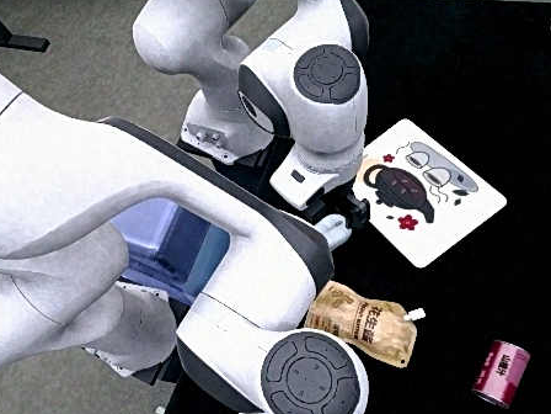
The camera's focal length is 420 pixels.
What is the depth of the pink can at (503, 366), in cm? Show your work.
Physical size ≈ 9.5 cm
Edge pixels: (489, 401), (513, 345)
Apparent size = sqrt((513 - 489)^2 + (401 - 345)^2) = 61 px
Depth = focal length * physical size / apparent size = 420 * 9.5 / 61 = 65.4 cm
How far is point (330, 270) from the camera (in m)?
0.391
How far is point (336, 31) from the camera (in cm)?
50.1
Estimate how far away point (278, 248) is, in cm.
37.0
